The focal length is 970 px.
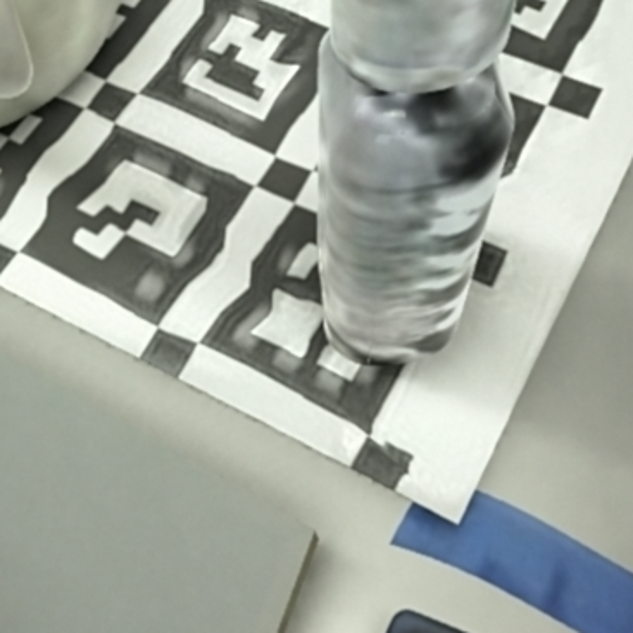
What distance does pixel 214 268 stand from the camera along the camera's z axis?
210 mm

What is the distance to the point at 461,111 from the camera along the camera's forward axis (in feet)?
0.44

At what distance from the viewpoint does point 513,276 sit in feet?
0.68

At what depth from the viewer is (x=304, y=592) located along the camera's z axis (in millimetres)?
184

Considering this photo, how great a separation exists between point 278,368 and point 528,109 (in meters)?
0.09

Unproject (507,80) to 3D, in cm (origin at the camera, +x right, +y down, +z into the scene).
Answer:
(4.5, -5.5, 22.8)

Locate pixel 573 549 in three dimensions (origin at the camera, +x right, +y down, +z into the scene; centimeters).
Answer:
(4.5, 4.1, 18.6)

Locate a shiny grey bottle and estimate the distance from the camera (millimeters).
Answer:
(382, 164), 137 millimeters

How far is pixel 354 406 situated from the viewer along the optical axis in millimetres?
196

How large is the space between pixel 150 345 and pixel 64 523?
0.132ft

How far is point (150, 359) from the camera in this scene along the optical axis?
201 millimetres

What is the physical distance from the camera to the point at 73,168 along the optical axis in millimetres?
222

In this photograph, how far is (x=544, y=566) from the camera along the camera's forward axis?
18.5 centimetres
